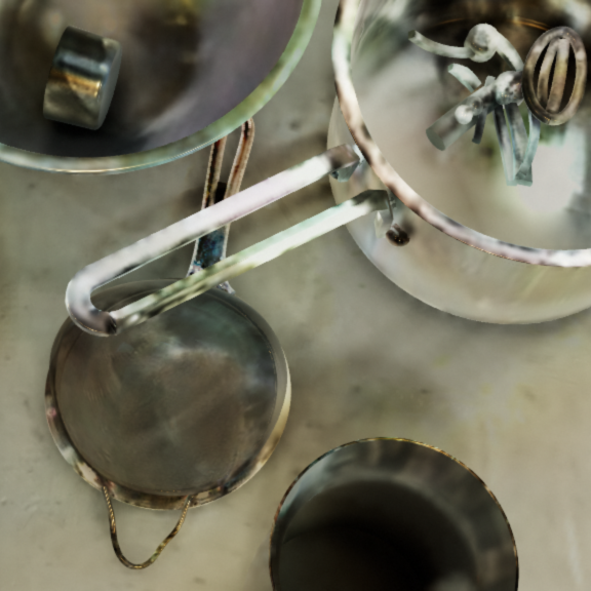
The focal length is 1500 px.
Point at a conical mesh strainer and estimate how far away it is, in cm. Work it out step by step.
Pixel: (141, 412)
Endpoints: (68, 463), (282, 347)
Span in the image = √((282 − 68)² + (463 − 347)²) = 243 px
Real span ≈ 10.3 cm
Distance = focal length × real span ÷ span in the image = 1500 × 10.3 ÷ 243 = 63.6 cm
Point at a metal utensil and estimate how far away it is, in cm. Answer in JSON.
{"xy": [519, 90], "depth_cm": 69.3}
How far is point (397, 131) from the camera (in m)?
0.694
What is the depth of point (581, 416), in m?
0.665
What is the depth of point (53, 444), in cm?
63.9
